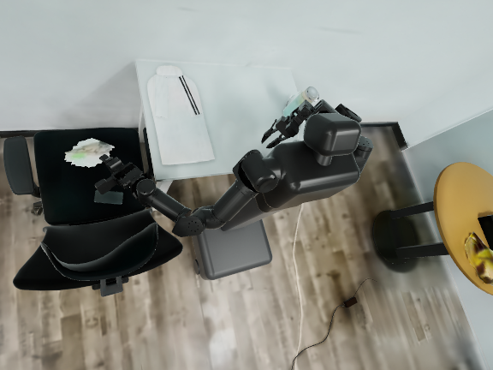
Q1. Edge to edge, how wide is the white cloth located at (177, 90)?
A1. I'd estimate 0.24 m.

